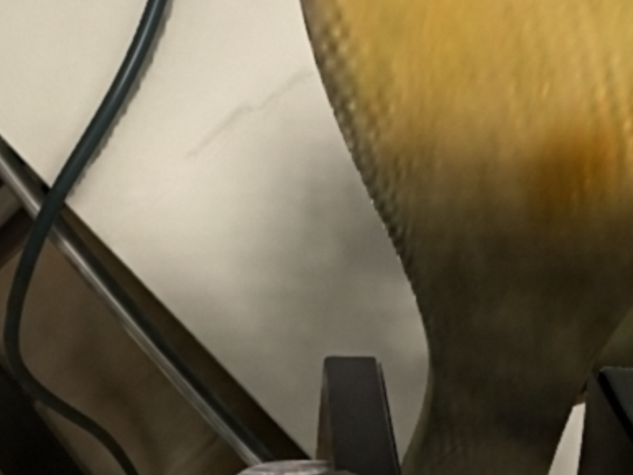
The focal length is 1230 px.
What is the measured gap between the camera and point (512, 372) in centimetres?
15.2

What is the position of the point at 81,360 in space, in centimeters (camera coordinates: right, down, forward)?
(-28.7, 15.1, 149.8)

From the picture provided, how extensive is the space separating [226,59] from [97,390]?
0.962 meters

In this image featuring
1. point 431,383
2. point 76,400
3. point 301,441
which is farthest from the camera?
point 76,400

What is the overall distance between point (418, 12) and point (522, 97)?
0.016 m

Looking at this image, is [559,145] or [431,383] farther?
[431,383]

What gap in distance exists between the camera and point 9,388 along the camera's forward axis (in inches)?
52.24

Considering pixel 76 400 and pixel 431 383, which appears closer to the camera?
pixel 431 383

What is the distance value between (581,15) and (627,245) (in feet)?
0.101

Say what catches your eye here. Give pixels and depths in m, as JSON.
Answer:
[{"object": "dark cable", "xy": [71, 171], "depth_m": 0.572}]

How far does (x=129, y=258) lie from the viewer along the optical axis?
0.588m

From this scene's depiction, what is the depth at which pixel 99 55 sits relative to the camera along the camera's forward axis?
1.969 feet

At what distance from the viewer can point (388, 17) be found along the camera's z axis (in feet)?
0.353

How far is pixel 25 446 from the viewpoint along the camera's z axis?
4.328 feet

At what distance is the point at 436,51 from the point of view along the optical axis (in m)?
0.112

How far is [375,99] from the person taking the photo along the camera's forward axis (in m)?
0.115

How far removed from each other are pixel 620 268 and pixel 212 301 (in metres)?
0.457

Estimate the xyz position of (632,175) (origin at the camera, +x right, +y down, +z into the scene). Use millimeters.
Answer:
(32, -6, 125)
